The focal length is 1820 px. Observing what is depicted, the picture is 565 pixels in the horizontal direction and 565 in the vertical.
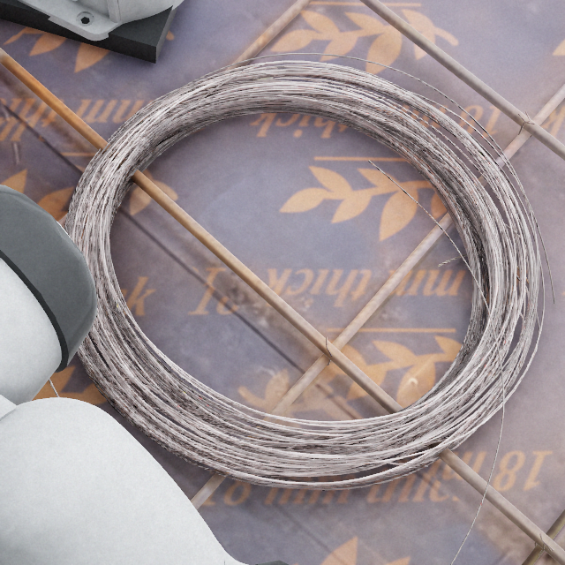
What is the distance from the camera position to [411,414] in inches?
59.68

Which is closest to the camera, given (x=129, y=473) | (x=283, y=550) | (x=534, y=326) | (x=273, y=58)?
(x=129, y=473)

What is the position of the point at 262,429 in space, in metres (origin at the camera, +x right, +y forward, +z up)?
(-0.017, 1.514, -0.122)

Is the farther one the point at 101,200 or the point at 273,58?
the point at 273,58

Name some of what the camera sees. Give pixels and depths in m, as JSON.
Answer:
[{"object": "wire coil", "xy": [335, 452], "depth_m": 1.515}]

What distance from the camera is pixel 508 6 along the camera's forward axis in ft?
5.90

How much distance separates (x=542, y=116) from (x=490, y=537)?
1.391 feet

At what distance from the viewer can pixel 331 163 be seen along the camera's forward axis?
169.7 cm

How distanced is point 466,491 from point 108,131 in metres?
0.47

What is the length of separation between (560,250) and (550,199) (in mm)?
55

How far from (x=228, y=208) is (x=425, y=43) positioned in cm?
25.4

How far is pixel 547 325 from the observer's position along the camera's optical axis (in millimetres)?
1637

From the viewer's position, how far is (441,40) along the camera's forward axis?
5.816 ft

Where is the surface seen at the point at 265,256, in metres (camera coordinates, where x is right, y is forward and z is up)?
(-0.016, 1.645, 0.024)

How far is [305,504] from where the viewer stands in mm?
1536

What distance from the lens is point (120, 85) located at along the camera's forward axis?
1.72 m

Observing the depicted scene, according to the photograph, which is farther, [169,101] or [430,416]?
[169,101]

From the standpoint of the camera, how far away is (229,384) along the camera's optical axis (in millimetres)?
1583
